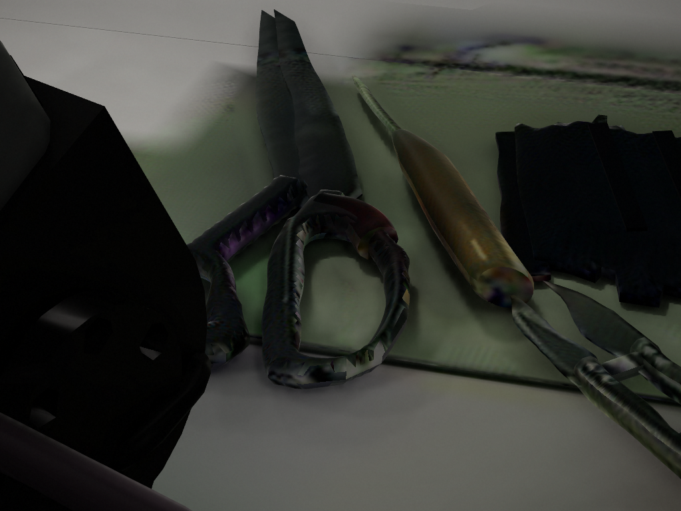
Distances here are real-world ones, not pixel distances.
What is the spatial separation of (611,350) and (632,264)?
0.143 ft

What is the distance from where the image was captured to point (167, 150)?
653 millimetres

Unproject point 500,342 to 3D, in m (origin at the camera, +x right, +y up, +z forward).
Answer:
(0.043, -0.023, 0.550)

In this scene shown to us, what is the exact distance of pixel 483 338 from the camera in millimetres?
553

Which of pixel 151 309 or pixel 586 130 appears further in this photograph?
pixel 586 130

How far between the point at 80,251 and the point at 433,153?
307 millimetres

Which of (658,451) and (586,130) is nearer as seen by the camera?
(658,451)

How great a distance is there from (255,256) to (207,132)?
0.082 metres

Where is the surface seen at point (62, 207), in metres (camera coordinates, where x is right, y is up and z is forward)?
(-0.042, 0.007, 0.309)

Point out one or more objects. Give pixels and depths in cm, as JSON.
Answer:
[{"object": "dark handled scissors", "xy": [306, 149], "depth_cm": 63.4}, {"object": "black cloth", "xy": [509, 213], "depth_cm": 60.5}, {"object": "wooden handled awl", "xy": [445, 207], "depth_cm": 58.1}, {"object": "metal thread snips", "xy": [609, 335], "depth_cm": 54.0}]

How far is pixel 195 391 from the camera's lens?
334 millimetres

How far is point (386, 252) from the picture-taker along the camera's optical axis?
57.5 cm

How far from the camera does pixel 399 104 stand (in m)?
0.677

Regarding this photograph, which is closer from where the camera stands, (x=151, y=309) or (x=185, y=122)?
(x=151, y=309)

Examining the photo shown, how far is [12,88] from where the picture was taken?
0.981 feet

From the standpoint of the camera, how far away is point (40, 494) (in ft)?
1.044

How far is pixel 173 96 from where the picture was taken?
687mm

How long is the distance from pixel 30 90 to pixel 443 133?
36.2 centimetres
